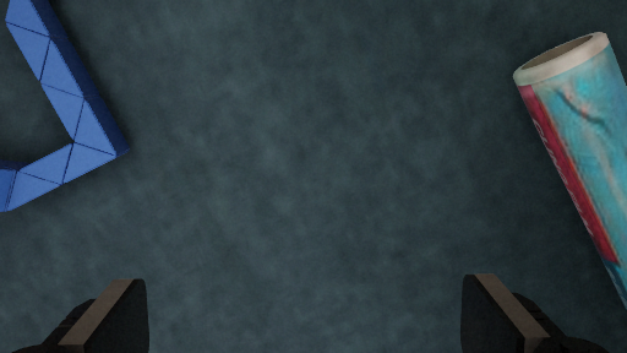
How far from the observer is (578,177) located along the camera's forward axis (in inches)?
11.77

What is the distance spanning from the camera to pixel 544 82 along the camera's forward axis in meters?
0.284

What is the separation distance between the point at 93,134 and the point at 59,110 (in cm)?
2.1

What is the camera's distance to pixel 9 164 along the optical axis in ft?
1.015

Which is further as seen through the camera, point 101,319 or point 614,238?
point 614,238

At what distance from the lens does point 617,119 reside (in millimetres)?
281

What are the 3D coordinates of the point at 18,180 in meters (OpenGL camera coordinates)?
(-0.155, -0.002, -0.306)

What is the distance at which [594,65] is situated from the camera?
27.5 centimetres

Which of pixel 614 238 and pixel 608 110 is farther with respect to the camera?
pixel 614 238

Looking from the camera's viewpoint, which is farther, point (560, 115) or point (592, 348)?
point (560, 115)

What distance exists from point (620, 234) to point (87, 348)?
10.91 inches

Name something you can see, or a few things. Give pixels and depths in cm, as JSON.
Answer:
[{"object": "blue snake puzzle", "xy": [93, 139], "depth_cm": 30.2}]

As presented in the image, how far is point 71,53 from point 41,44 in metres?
0.018

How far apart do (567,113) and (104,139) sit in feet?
0.769

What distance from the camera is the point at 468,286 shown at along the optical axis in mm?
143

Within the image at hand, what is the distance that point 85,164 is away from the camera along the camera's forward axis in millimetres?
305

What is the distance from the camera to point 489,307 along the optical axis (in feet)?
0.417

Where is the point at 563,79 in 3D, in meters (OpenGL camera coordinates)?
(0.120, 0.047, -0.278)
